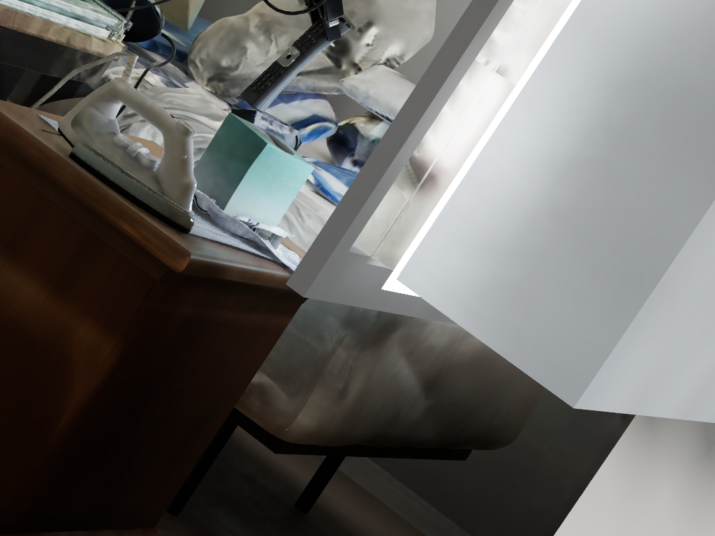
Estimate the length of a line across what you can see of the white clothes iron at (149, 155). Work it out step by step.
Real span ≈ 21.6 cm
Edges: (90, 93), (192, 200)
Apparent span = sqrt((192 - 90)^2 + (200 - 93)^2) = 148 px
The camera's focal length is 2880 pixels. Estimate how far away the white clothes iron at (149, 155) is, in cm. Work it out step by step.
Distance from the camera = focal length * real span / apparent span = 2880 * 21.6 / 148 = 420.3 cm
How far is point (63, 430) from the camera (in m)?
4.071
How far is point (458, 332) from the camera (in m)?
5.181
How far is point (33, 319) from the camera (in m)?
4.085
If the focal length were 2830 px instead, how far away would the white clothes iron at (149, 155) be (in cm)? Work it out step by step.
Distance from the camera = focal length * real span / apparent span = 2830 * 21.6 / 148 = 413.0 cm
